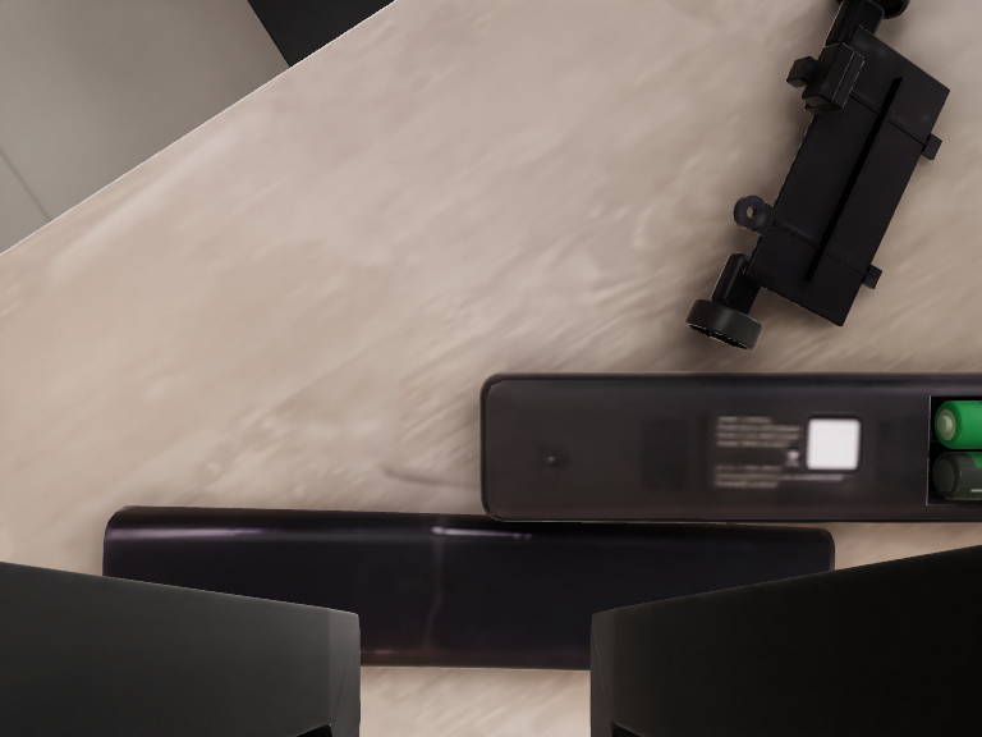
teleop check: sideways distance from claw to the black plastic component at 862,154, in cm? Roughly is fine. It's 8 centimetres right.
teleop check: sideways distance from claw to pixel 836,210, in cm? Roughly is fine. It's 8 centimetres right.
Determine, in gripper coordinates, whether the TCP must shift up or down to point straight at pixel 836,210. The gripper should go up.
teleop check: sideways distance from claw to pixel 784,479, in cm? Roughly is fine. It's 7 centimetres right.
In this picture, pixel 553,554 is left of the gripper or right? Pretty sure it's right.
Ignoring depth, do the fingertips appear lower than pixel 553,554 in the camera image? Yes.
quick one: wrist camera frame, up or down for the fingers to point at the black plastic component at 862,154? Should be up.
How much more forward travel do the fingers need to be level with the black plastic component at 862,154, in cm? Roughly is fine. 9 centimetres from the fingertips.
